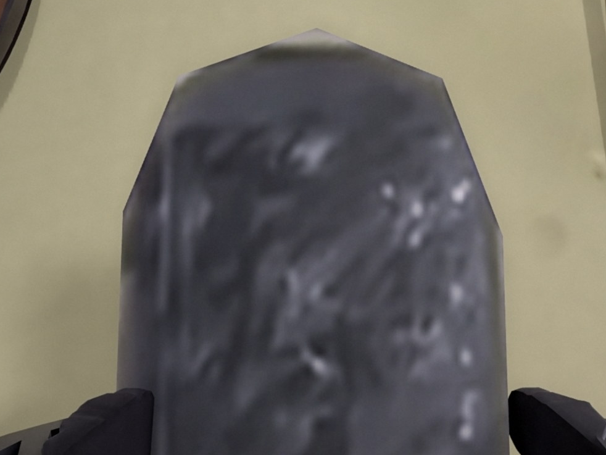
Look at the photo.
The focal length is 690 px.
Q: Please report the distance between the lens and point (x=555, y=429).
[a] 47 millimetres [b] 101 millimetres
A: b
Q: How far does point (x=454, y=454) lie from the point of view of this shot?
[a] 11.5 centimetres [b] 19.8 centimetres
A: a
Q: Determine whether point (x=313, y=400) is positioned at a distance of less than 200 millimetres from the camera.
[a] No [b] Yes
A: b
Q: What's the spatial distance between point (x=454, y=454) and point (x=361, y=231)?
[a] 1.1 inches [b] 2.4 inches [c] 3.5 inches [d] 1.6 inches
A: d
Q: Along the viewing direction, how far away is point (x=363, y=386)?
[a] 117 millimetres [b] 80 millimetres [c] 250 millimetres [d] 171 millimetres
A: a
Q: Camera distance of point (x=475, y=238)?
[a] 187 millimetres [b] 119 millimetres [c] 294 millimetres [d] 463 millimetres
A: b
